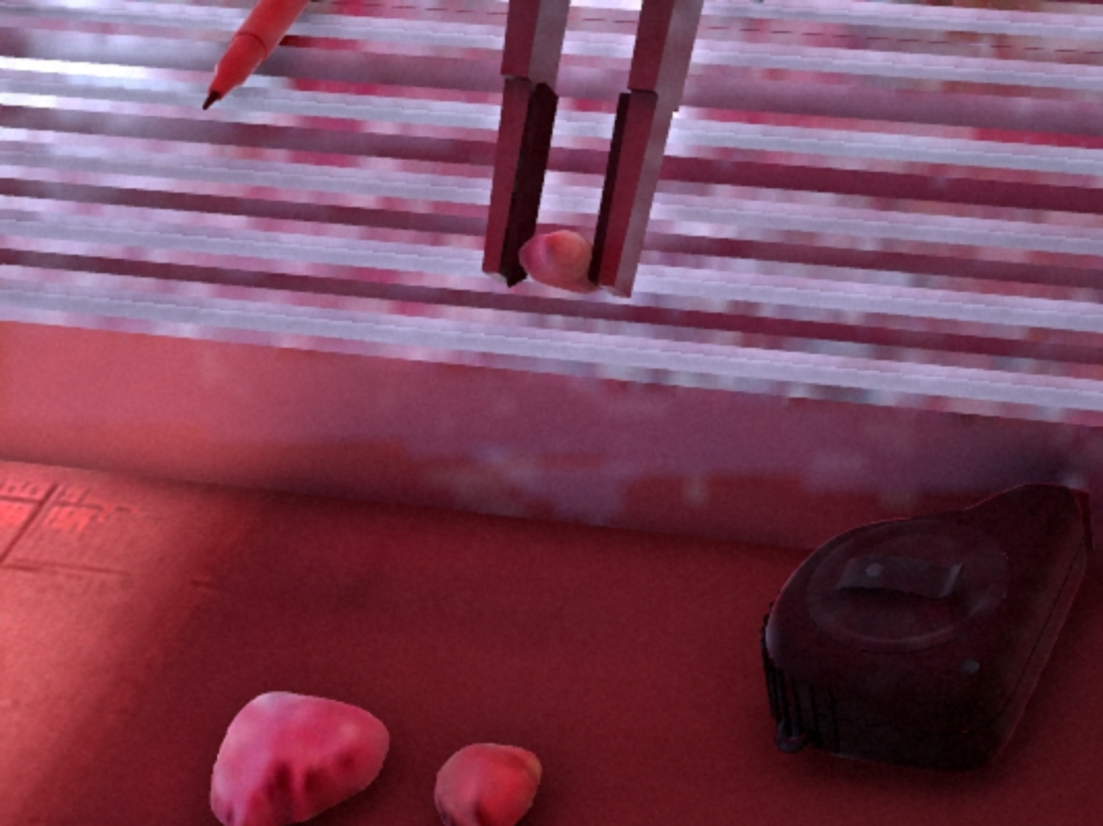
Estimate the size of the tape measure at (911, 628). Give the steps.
True span ≈ 7.1 cm
Endpoints: (761, 628), (1061, 628)
Span in the image = 1061 − 761 = 300 px
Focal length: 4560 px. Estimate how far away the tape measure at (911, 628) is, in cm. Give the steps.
Depth = focal length × true span / span in the image = 4560 × 7.1 / 300 = 107.9 cm
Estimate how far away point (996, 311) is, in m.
1.118
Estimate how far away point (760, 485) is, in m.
1.100
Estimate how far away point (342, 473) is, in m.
1.146
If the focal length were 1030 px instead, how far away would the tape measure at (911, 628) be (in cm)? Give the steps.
Depth = focal length × true span / span in the image = 1030 × 7.1 / 300 = 24.4 cm
